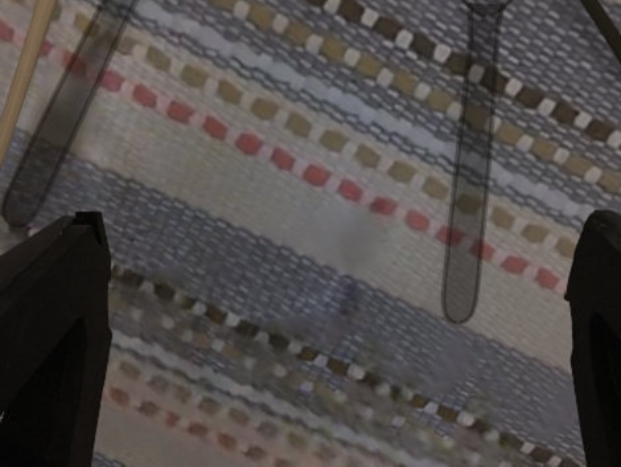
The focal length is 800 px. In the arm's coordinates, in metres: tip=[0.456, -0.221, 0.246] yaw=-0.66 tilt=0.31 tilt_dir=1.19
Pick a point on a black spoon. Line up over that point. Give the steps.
Black spoon: at (607, 27)
Spot straight below the gripper: (384, 18)
Offset right in the image ≈ 0.070 m
Offset up in the image ≈ 0.001 m
Image right, in the arm's axes = (cos(yaw), sin(yaw)) = (cos(-0.66), sin(-0.66)) = (0.790, -0.613)
Image up, in the arm's axes = (-sin(yaw), cos(yaw)) = (0.613, 0.790)
Move = offset right * image right + offset up * image up = 0.070 * (0.790, -0.613) + 0.001 * (0.613, 0.790) = (0.056, -0.042) m
New position = tip + move = (0.456, -0.221) + (0.056, -0.042) = (0.512, -0.263) m
Length of the move = sqrt(0.056^2 + (-0.042)^2) = 0.070 m
Lined up before the move (within 0.02 m)? 0.070 >= 0.02, so no
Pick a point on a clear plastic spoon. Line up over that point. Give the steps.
Clear plastic spoon: at (64, 98)
Spot straight below the gripper: (384, 18)
Offset right in the image ≈ -0.111 m
Offset up in the image ≈ -0.028 m
Image right, in the arm's axes = (cos(yaw), sin(yaw)) = (cos(-0.66), sin(-0.66)) = (0.790, -0.613)
Image up, in the arm's axes = (-sin(yaw), cos(yaw)) = (0.613, 0.790)
Move = offset right * image right + offset up * image up = -0.111 * (0.790, -0.613) + (-0.028) * (0.613, 0.790) = (-0.105, 0.046) m
New position = tip + move = (0.456, -0.221) + (-0.105, 0.046) = (0.351, -0.175) m
Length of the move = sqrt((-0.105)^2 + 0.046^2) = 0.115 m
Lined up before the move (within 0.02 m)? 0.115 >= 0.02, so no
